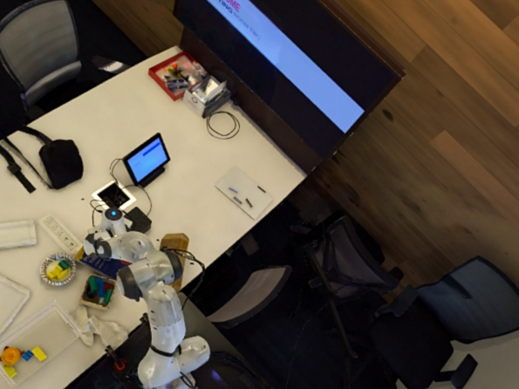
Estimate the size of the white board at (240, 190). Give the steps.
Physical span: about 29.4 cm
Edges: (224, 176), (263, 209)
Span in pixels = sqrt((263 - 224)^2 + (209 - 176)^2) = 51 px
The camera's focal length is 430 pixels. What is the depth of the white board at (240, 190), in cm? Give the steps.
Distance from the camera = focal length * physical span / span in pixels = 430 * 29.4 / 51 = 247.9 cm
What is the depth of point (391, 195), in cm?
272.7
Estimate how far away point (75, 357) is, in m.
1.869
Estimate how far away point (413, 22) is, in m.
2.011
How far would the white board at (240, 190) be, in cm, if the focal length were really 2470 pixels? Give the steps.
Distance from the camera = focal length * physical span / span in pixels = 2470 * 29.4 / 51 = 1423.9 cm
